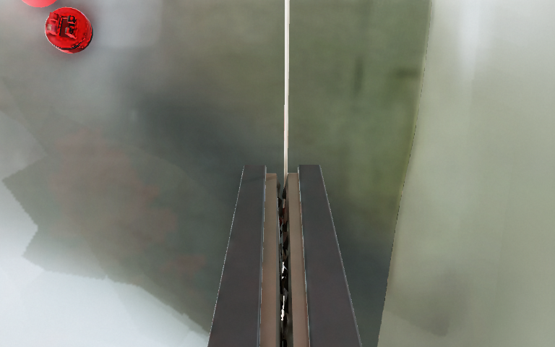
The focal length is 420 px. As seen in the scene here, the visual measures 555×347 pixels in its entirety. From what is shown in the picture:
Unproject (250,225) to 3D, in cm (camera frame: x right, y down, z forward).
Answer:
(-0.4, 0.8, 6.5)

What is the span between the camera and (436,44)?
13.4 centimetres

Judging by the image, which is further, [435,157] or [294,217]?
[435,157]

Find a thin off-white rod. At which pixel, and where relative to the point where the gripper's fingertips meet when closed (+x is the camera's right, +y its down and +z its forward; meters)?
[287, 90], offset (0.001, -0.022, -0.019)

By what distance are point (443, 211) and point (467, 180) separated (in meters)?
0.013

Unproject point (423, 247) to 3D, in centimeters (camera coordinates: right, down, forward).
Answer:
(4.6, 2.3, 13.1)

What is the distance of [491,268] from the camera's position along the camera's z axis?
0.433 ft

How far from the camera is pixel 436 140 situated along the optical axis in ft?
0.436

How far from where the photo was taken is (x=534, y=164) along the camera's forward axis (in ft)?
0.439

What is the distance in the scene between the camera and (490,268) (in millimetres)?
132

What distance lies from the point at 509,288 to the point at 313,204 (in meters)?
0.098

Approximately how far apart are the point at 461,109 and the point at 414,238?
0.044m

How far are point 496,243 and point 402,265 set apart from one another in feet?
0.103

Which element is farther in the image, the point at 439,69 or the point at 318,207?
the point at 439,69

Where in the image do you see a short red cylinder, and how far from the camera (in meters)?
[80,40], 0.125 meters

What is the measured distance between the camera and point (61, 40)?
12.5 cm

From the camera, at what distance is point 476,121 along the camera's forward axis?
13.4 cm

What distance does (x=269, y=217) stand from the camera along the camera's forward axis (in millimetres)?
68
